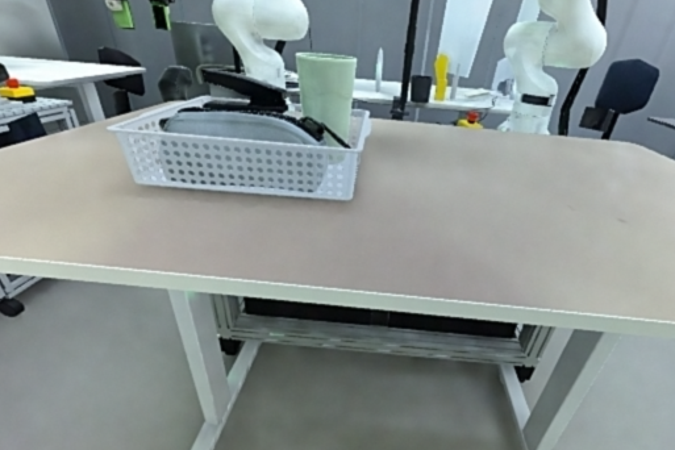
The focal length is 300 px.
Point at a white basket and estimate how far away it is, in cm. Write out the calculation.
Pixel: (336, 180)
Opposite edges: (117, 136), (360, 155)
Size in the image = sqrt((360 - 117)**2 + (155 - 136)**2) = 244 px
Real size ~ 27.8 cm
Distance from the camera = focal length * real size / size in the image = 300 * 27.8 / 244 = 34.2 cm
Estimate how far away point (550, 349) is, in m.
1.23
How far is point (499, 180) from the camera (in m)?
0.49
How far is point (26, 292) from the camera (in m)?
1.27
